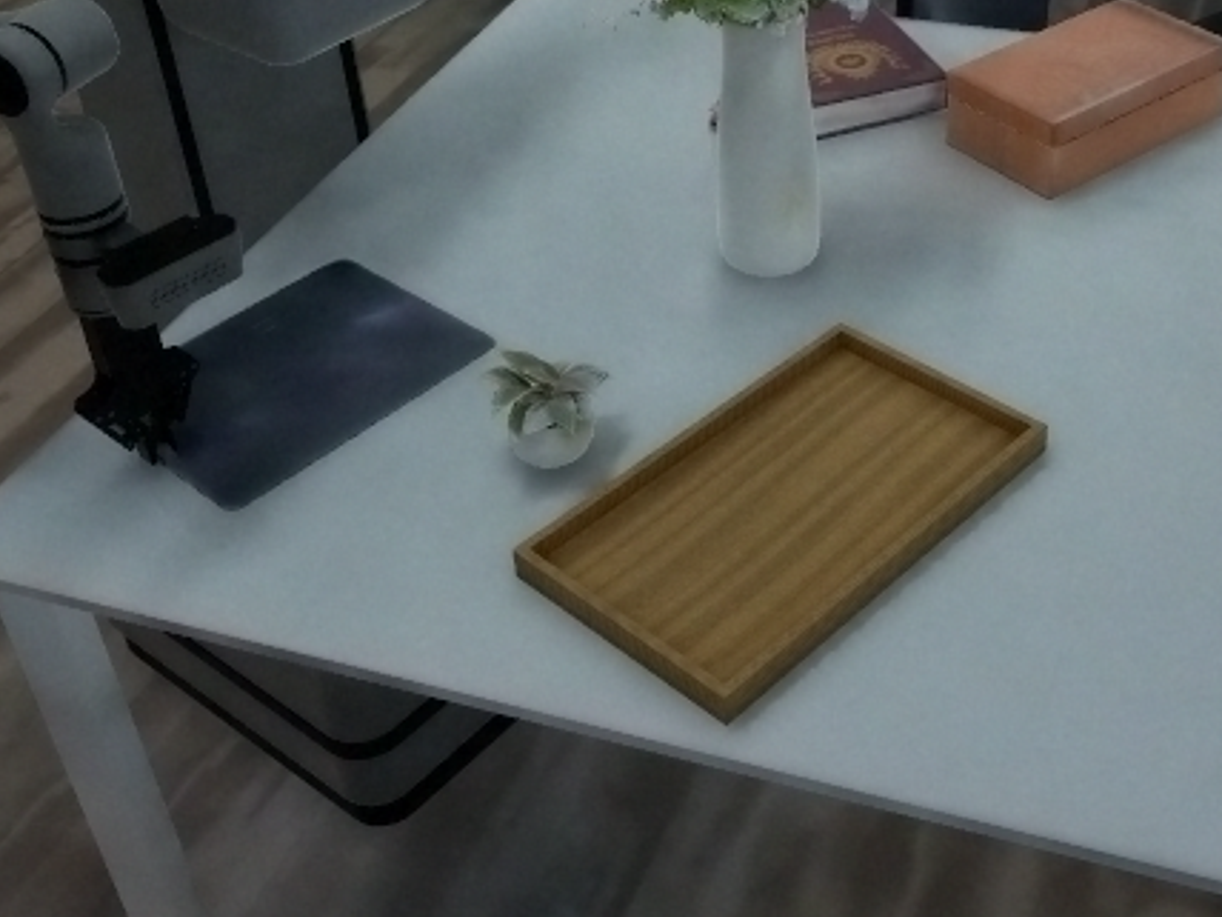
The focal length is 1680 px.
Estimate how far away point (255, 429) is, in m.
1.29
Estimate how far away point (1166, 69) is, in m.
1.57
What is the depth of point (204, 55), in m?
1.56
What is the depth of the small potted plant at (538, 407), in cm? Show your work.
True span ≈ 7.4 cm
Opposite edges: (529, 462), (546, 362)
Apparent span = √((546 - 529)² + (462 - 362)²) = 101 px
Depth = focal length · true span / apparent span = 1680 · 7.4 / 101 = 123.1 cm
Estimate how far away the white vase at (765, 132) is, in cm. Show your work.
True span ≈ 8.0 cm
Opposite edges: (717, 132), (813, 132)
Apparent span = 813 - 717 = 96 px
Depth = focal length · true span / apparent span = 1680 · 8.0 / 96 = 140.0 cm
